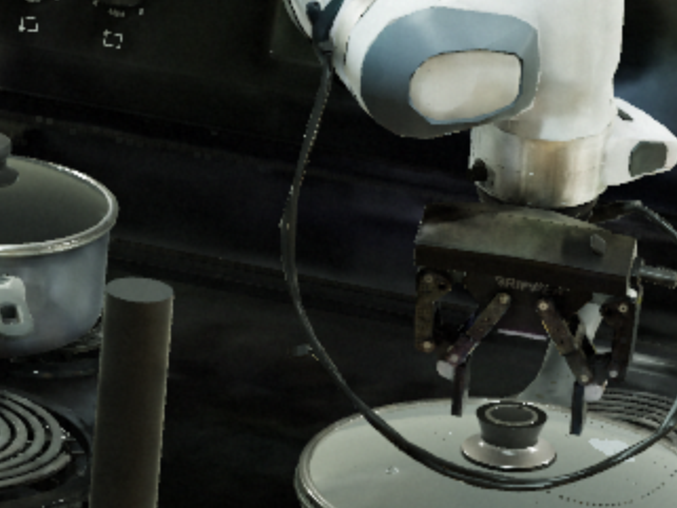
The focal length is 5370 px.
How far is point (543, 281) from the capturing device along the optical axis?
325.8 centimetres

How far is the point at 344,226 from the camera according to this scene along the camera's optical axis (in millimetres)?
3896

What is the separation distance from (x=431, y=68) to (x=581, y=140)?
0.407 feet

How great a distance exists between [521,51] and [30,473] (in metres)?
0.52

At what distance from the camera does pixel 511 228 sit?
3.26 meters

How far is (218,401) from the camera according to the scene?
371.9cm

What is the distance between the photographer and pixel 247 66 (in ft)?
12.70

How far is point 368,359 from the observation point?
3.82 meters

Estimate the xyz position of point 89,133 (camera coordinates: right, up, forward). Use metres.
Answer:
(-0.182, 0.088, 3.937)

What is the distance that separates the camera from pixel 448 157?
3849 mm

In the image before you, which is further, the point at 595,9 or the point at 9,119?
the point at 9,119

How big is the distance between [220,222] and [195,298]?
0.06 metres

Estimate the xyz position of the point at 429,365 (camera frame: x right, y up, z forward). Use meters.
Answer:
(0.064, -0.079, 3.814)

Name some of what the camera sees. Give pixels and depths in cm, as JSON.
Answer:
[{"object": "dark pot", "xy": [36, 317], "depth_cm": 370.6}]

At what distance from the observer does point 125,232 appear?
12.970ft

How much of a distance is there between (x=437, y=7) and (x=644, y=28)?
0.60 metres

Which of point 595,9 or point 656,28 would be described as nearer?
point 595,9
